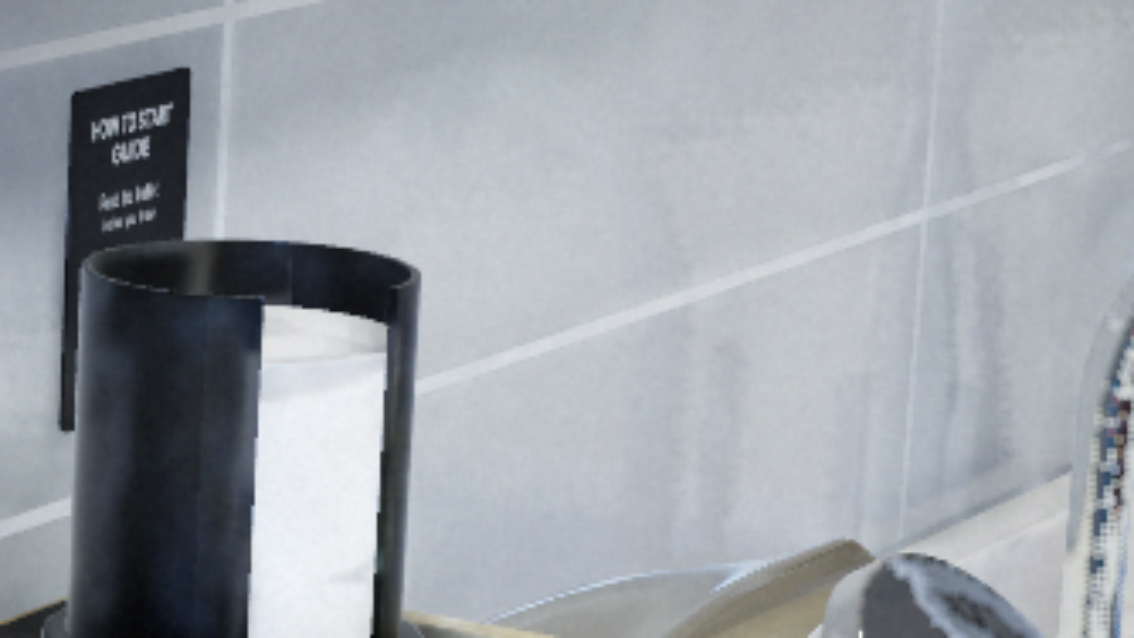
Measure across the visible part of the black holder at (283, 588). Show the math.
True span: about 6.7 cm
Edge pixels: (72, 476), (410, 476)
Span in pixels = 410 - 72 = 338 px
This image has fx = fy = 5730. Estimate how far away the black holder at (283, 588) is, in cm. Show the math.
Distance from the camera = focal length * true span / span in pixels = 5730 * 6.7 / 338 = 113.6 cm
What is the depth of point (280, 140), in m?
1.312
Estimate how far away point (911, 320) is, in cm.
164.8
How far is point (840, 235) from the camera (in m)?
1.594
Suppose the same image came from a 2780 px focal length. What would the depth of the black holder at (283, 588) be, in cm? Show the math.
Distance from the camera = focal length * true span / span in pixels = 2780 * 6.7 / 338 = 55.1 cm
